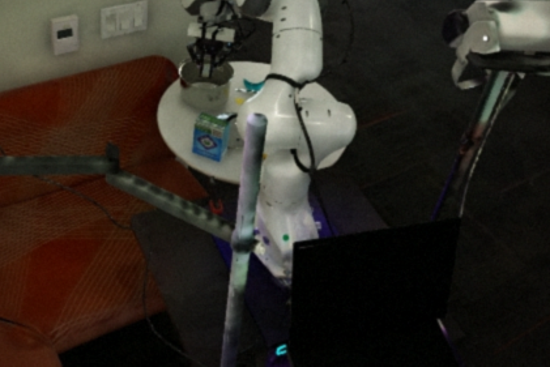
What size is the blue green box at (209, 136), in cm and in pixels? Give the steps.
True size ≈ 10.2 cm
Edges: (193, 135), (228, 139)
Size in the image = √((228 − 193)² + (139 − 135)²) = 35 px
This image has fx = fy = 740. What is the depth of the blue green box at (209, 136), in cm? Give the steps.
Distance = focal length × true size / size in the image = 740 × 10.2 / 35 = 215.7 cm
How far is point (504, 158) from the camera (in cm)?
347.0
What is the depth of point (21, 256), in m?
2.143
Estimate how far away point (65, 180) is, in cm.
239.6
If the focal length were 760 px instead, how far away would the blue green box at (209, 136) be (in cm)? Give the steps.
Distance = focal length × true size / size in the image = 760 × 10.2 / 35 = 221.5 cm
